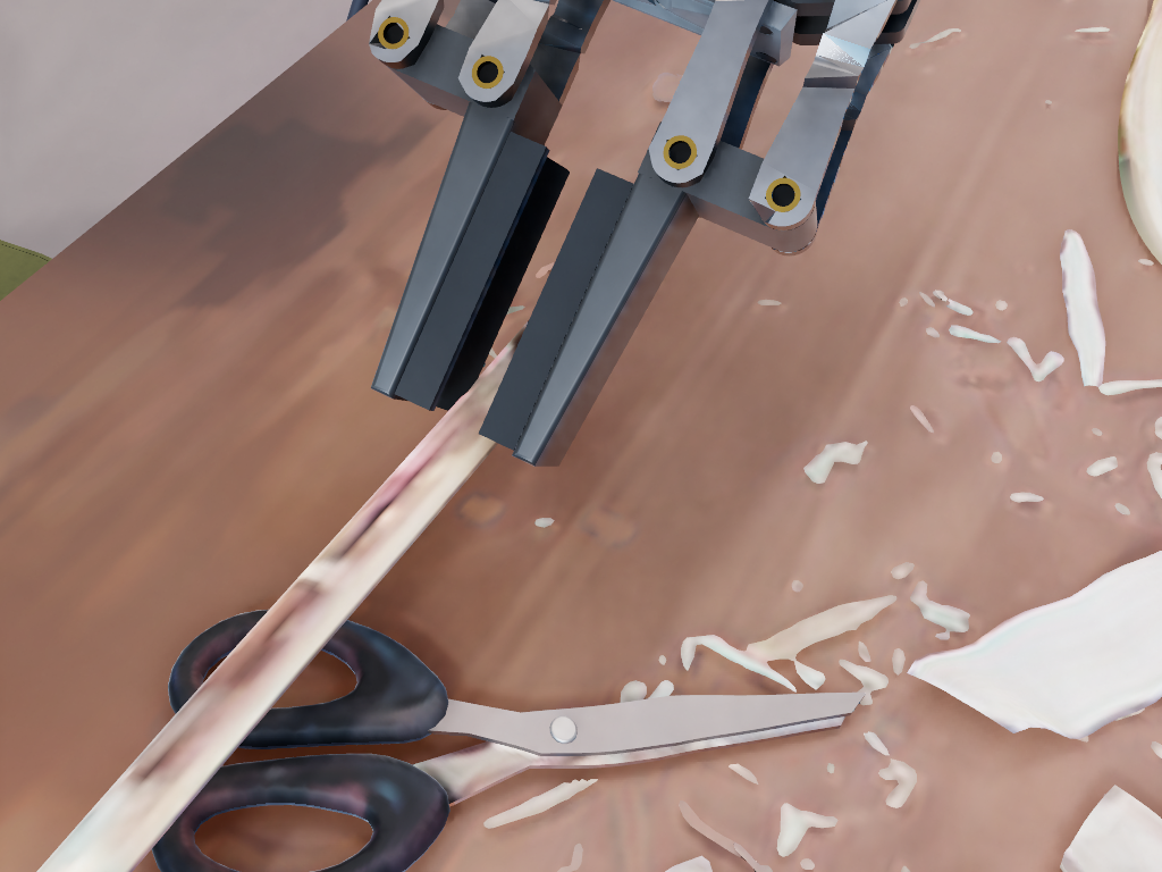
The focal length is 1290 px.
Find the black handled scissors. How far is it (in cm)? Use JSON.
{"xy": [636, 735], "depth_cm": 26.0}
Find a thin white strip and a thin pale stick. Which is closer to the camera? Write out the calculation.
Thin white strip: at (1080, 275), depth: about 35.8 cm
Thin pale stick: at (323, 600), depth: about 22.5 cm
Depths: 22.5 < 35.8
Closer: thin pale stick
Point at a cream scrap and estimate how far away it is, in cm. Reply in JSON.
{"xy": [849, 611], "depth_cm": 28.5}
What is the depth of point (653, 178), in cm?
23.3
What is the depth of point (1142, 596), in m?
0.29
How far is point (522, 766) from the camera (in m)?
0.26
